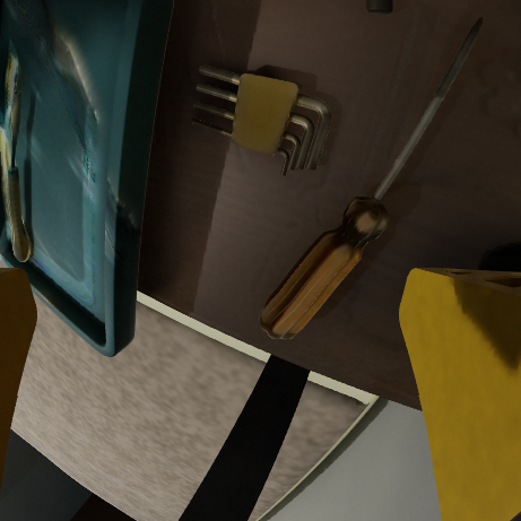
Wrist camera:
How far must the end effector travel sideways and vertically to aim directly at the teal tool case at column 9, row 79? Use millimeters.
Left 124 millimeters, up 51 millimeters.
How far must the end effector travel sideways and vertically to aim directly at the surface at column 32, row 49? Use millimeters.
Left 99 millimeters, up 65 millimeters.
How far does the hand need to go straight ahead to be even with the teal tool case? Use millimeters.
Approximately 134 millimeters.
Please estimate how far the surface at column 32, row 49 lies ahead of the gripper tips along its pointing axis. Use millimeters.
Approximately 118 millimeters.
